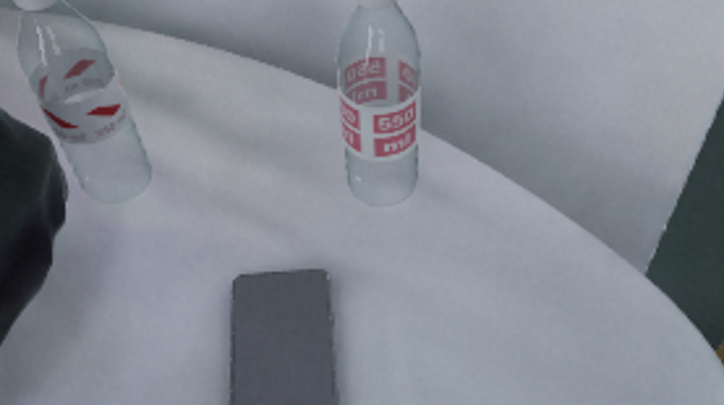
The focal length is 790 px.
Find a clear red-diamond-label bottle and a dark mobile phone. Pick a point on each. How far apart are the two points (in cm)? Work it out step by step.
Clear red-diamond-label bottle: at (87, 87), depth ≈ 56.8 cm
Dark mobile phone: at (286, 307), depth ≈ 59.8 cm
Gap across the image ≈ 21.4 cm
Depth gap = 59.8 - 56.8 = 3.0 cm
Distance = sqrt(gap across the image^2 + depth gap^2) = sqrt(21.4^2 + 3.0^2) = 21.6 cm
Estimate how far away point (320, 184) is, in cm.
68.8
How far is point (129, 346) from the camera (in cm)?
58.7
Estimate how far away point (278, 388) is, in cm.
55.7
